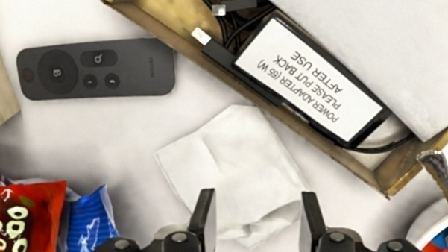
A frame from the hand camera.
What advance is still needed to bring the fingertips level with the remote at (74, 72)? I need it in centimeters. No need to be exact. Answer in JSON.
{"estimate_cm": 14}
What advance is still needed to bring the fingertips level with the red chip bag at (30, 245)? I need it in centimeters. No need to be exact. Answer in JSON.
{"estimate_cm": 10}
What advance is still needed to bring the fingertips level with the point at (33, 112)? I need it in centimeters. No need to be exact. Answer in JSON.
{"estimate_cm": 15}
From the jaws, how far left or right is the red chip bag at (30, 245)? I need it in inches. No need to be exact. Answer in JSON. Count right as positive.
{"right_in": -8}
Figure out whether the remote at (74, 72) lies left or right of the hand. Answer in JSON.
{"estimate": "left"}
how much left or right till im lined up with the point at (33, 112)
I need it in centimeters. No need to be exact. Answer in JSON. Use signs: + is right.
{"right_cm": -20}
